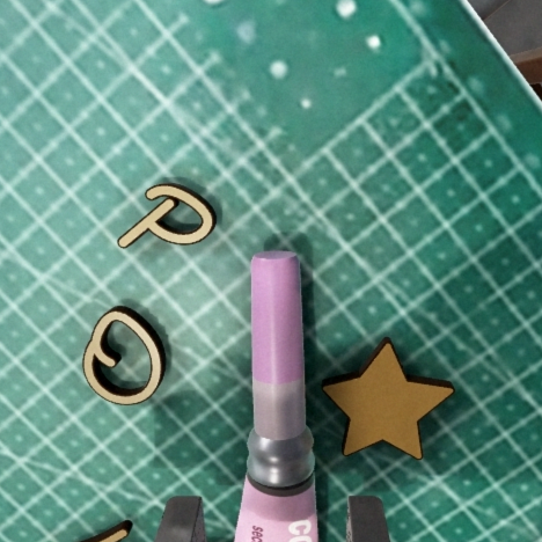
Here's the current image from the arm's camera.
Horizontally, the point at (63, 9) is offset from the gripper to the left.
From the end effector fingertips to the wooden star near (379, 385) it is 0.04 m.
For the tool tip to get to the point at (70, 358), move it 0.05 m left, 0.03 m up and 0.03 m forward.
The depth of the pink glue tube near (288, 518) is 0.12 m.
